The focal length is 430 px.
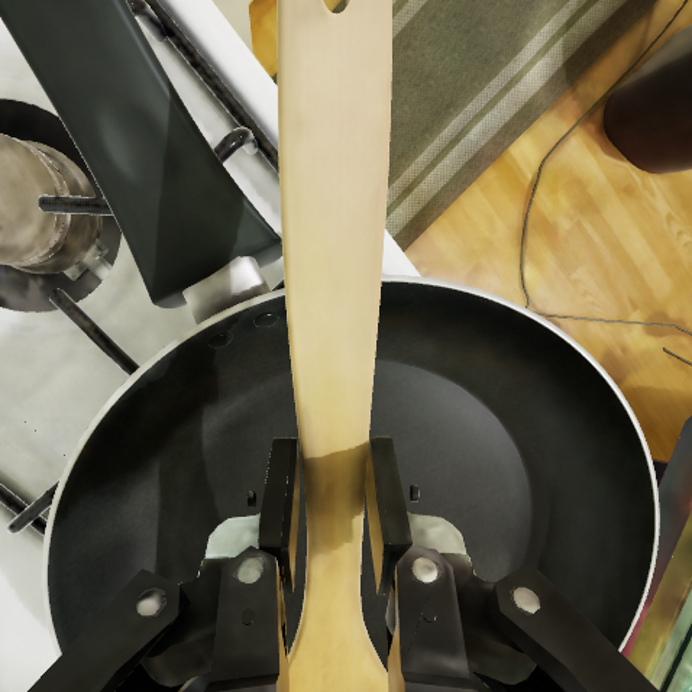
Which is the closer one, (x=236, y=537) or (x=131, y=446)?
(x=236, y=537)

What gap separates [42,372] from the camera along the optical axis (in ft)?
0.76

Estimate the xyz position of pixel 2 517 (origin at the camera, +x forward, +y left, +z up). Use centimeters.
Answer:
(21.5, 18.8, -9.4)

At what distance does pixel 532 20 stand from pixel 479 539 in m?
1.29

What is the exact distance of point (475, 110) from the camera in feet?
3.71

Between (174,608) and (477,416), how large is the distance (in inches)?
6.67

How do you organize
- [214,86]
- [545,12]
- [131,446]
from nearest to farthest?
[131,446], [214,86], [545,12]

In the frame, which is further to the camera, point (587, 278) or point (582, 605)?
point (587, 278)

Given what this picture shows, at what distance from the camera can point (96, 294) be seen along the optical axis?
228mm

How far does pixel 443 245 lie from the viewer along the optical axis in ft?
3.86

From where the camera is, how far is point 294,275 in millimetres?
105

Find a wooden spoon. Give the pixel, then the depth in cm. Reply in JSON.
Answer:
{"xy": [323, 191], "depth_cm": 10.1}

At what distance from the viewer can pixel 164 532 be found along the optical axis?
19.7 cm

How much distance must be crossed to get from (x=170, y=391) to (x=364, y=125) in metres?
0.12

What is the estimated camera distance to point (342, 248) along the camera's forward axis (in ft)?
0.34

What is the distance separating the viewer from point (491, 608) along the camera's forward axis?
0.08 m

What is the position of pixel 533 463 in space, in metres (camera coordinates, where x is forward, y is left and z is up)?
(0.221, -0.096, -0.062)

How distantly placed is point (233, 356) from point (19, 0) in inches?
4.59
